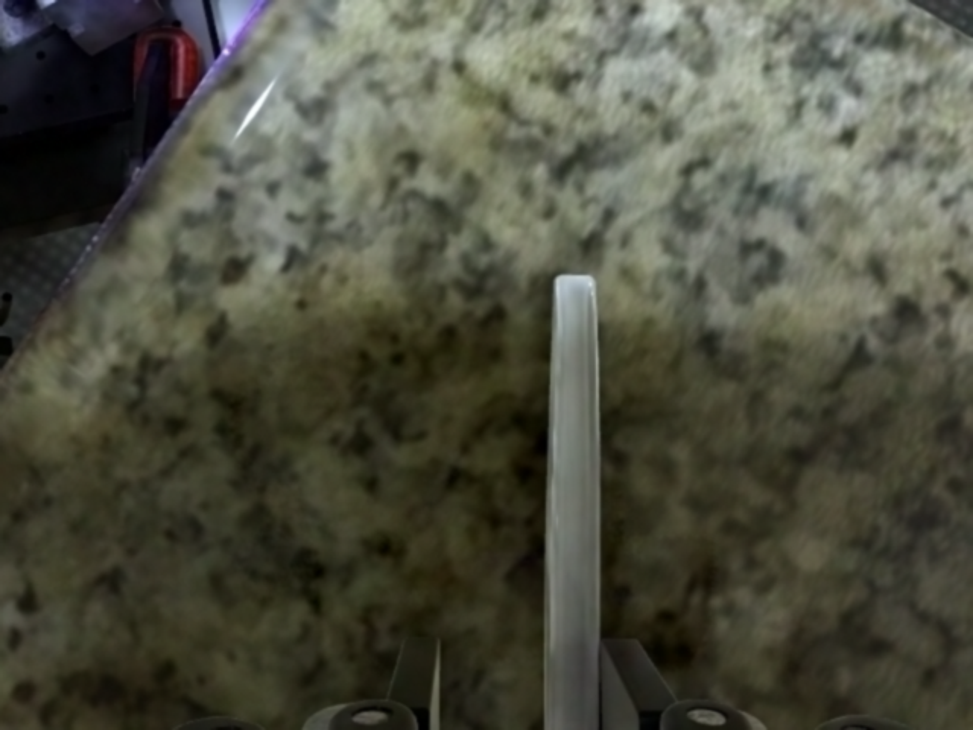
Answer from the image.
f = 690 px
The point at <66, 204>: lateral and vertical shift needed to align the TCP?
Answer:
Left by 23.8 cm / up by 17.0 cm
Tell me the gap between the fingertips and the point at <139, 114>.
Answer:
33.0 cm
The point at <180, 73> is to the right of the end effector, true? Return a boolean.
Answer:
False
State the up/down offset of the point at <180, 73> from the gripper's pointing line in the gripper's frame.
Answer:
Up by 23.2 cm
